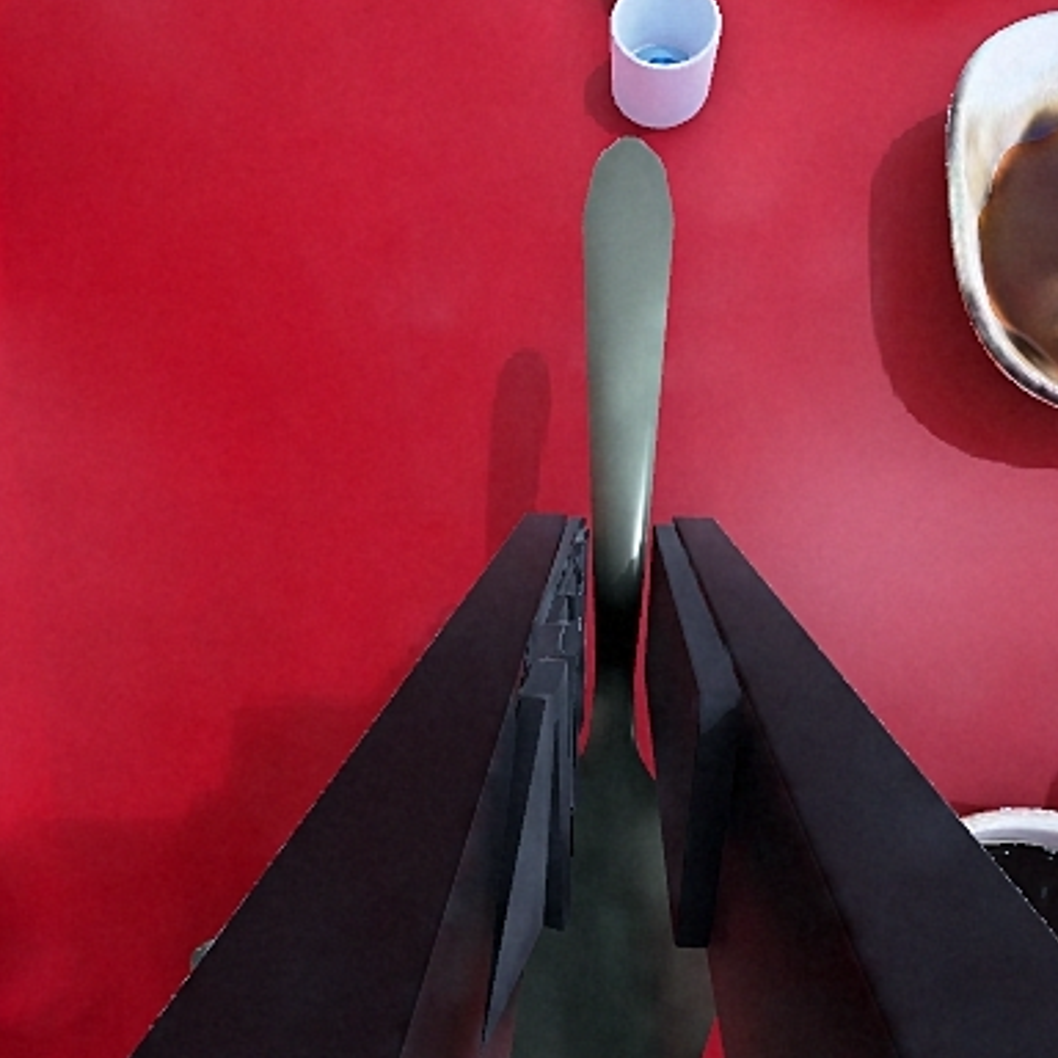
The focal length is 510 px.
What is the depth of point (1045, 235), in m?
0.138
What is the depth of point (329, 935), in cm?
2.0
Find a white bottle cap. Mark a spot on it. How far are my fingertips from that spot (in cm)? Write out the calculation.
Where the fingertips would meet: pixel (617, 603), depth ≈ 8.3 cm
White bottle cap: pixel (676, 15), depth ≈ 14.8 cm
Forward = object depth - fingertip depth = 14.8 - 8.3 = 6.5 cm
Right of the fingertips ≈ 1.9 cm
Down from the fingertips ≈ -16.5 cm
Distance = √(forward² + right² + down²) = √(6.5² + 1.9² + (-16.5)²) = 17.8 cm
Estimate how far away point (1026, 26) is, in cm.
13.0
